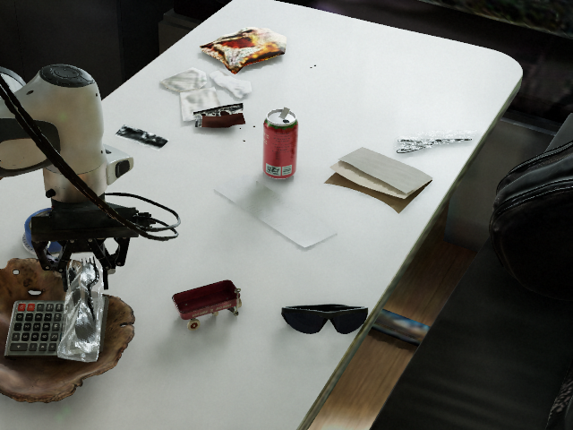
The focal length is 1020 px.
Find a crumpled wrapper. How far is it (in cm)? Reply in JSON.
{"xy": [211, 121], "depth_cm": 207.2}
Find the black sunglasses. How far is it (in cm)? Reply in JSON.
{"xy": [346, 320], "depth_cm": 157.8}
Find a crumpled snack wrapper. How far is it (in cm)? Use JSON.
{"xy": [254, 48], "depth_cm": 231.8}
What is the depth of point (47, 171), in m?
1.377
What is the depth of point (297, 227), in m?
1.809
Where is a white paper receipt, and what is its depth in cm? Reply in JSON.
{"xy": [278, 219], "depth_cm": 182.8}
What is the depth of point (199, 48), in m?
2.357
